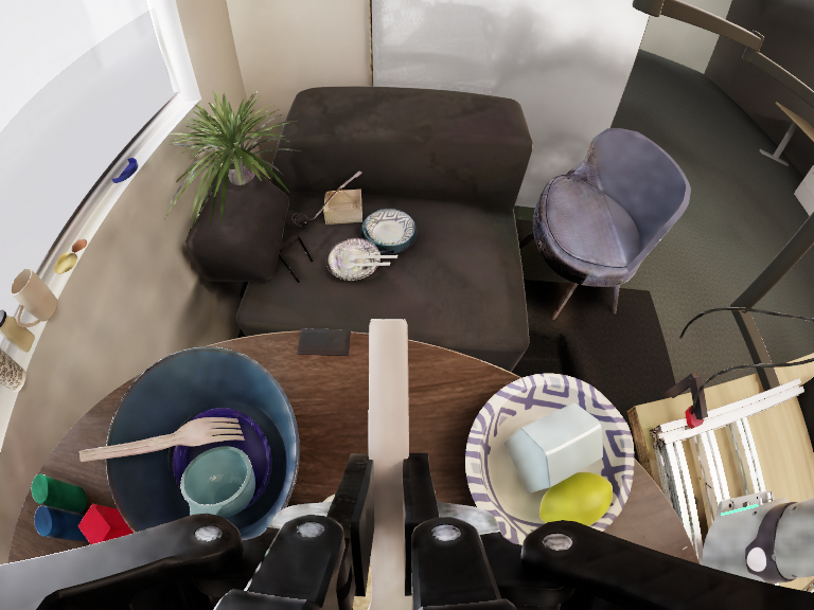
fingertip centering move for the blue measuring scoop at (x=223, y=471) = Left 6 inches, then down 4 inches
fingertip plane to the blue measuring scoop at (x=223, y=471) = 7 inches
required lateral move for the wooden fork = Left
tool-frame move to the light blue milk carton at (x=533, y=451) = Right 4 inches, then down 2 inches, then forward 6 inches
